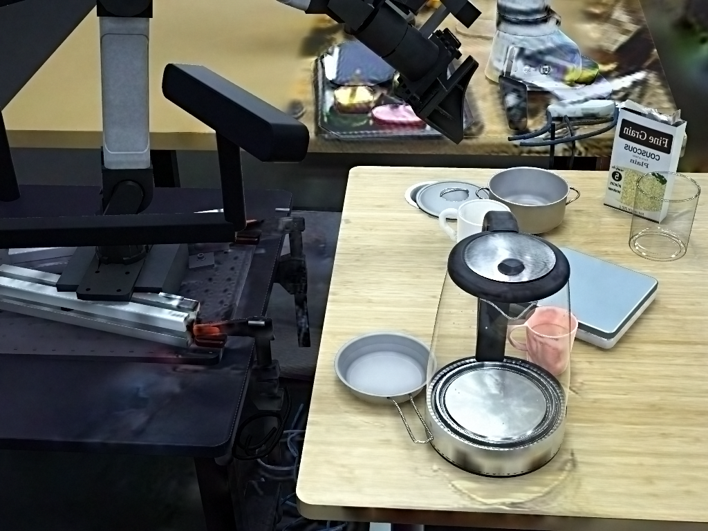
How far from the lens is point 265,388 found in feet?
4.16

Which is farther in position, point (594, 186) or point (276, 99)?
point (276, 99)

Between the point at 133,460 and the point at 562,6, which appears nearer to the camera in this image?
the point at 133,460

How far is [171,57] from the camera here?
226.1 cm

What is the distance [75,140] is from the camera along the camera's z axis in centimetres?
195.7

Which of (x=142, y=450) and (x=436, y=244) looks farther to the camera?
(x=436, y=244)

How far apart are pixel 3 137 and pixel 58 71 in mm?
721

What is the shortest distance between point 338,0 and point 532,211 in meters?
0.45

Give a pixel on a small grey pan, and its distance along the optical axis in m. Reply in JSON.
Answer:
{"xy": [381, 357], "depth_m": 1.213}

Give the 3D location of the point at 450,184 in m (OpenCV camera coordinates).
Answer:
(0.154, -0.129, 1.560)

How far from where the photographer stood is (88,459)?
2185 millimetres

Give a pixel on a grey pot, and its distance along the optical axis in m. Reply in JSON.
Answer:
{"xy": [529, 198], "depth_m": 1.530}

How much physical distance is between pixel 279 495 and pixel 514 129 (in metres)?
0.86

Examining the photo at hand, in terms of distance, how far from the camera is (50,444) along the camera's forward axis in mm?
1122

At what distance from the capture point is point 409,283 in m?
1.35

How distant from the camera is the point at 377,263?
1393 millimetres

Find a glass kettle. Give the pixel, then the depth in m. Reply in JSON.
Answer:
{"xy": [523, 339], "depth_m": 0.955}

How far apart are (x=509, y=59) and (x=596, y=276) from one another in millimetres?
991

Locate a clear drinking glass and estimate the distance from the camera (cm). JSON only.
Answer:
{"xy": [660, 216], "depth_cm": 134.2}

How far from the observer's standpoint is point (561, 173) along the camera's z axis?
5.274ft

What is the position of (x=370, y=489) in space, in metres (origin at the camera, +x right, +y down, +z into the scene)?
(0.017, 0.236, 1.030)
